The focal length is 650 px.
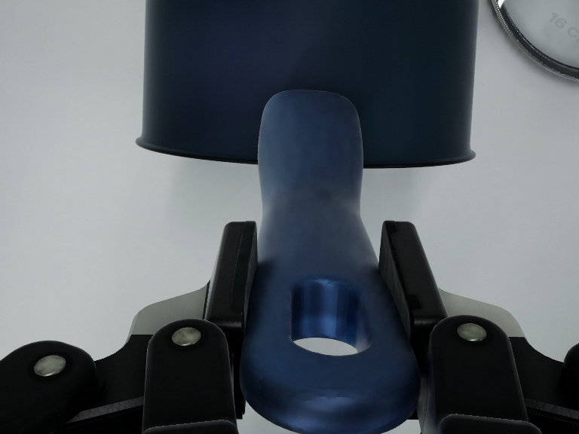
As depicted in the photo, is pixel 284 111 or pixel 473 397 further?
pixel 284 111

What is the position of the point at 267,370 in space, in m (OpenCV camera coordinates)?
(-0.003, 0.022, 0.095)

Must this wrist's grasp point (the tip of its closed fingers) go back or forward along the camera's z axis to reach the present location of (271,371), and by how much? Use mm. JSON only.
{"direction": "back", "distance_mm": 49}

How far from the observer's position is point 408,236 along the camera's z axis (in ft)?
0.428

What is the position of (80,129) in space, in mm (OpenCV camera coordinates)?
(-146, -61, 456)

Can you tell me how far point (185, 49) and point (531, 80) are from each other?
271mm

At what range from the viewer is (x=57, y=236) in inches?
19.18

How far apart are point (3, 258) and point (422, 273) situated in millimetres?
447

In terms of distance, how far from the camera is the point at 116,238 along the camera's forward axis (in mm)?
488

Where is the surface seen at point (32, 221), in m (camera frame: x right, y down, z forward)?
(-0.190, 0.003, 0.482)

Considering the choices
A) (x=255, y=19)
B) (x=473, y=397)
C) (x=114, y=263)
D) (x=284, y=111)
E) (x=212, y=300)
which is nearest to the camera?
(x=473, y=397)

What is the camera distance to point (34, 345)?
0.315ft

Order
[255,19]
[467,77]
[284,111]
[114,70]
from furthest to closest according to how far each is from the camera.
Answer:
[114,70]
[467,77]
[255,19]
[284,111]

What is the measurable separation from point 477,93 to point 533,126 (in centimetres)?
4.8

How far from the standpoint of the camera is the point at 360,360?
9.7cm

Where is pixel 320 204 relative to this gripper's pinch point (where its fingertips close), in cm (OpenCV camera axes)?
(0.2, -1.3, 2.8)

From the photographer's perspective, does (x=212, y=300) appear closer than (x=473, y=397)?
No

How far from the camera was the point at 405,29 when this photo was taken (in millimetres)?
258

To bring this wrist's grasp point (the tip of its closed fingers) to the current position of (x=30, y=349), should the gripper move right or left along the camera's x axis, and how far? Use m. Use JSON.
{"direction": "left", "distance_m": 0.044}

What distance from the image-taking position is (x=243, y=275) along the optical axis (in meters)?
0.117

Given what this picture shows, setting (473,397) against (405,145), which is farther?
(405,145)

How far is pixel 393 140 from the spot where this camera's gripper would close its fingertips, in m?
0.132

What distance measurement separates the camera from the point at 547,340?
1.716 ft

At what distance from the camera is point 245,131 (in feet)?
0.855

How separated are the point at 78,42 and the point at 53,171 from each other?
9.5cm

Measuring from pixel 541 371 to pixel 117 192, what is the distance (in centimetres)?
41.1

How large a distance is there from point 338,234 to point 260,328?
1.96 inches
